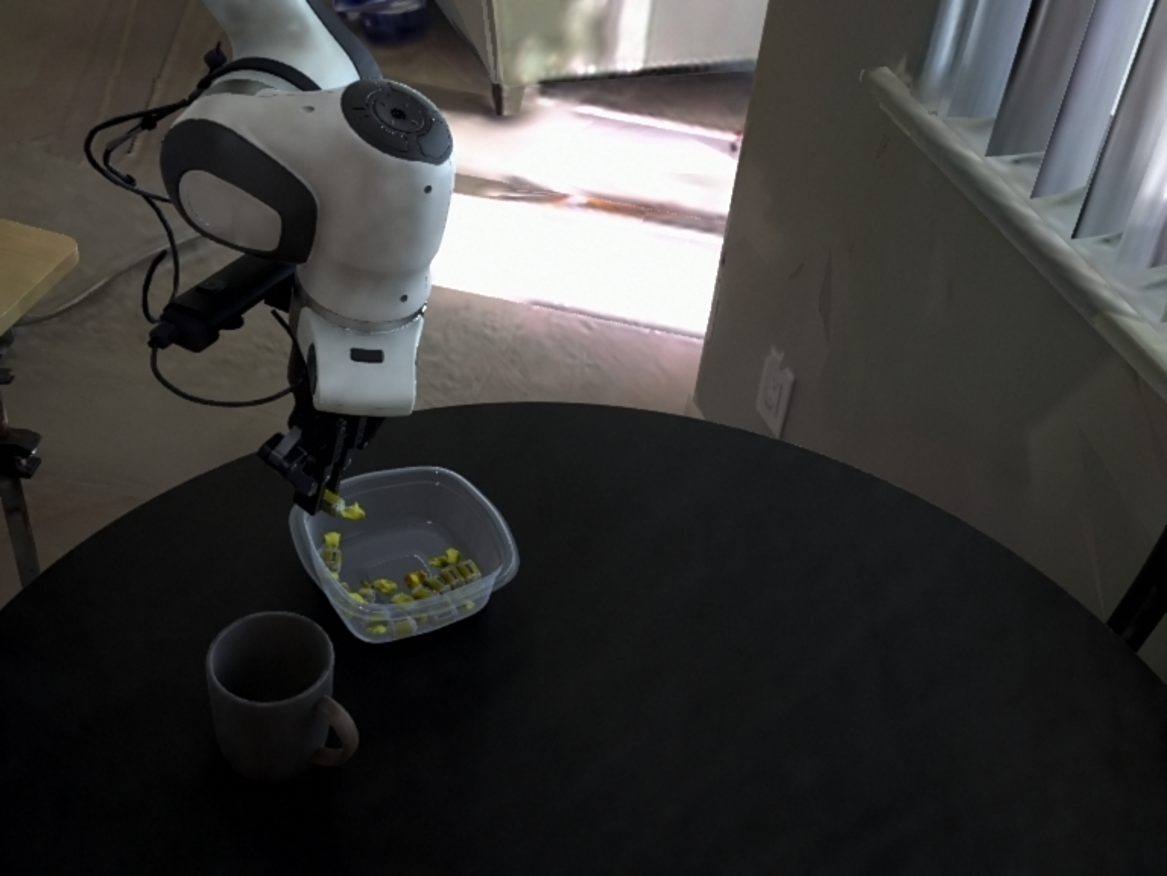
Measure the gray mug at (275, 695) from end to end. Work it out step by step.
Actual size ≈ 12.5 cm
Edges: (251, 614), (299, 777)
Size in pixels = √((299 − 251)² + (777 − 614)²) = 170 px
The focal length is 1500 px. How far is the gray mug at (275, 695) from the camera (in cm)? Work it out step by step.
Depth = focal length × actual size / size in pixels = 1500 × 12.5 / 170 = 110.3 cm
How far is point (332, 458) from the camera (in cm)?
107.4
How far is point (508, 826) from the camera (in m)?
1.113
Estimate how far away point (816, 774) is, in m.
1.180
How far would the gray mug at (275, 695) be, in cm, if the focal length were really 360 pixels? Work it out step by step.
Depth = focal length × actual size / size in pixels = 360 × 12.5 / 170 = 26.5 cm
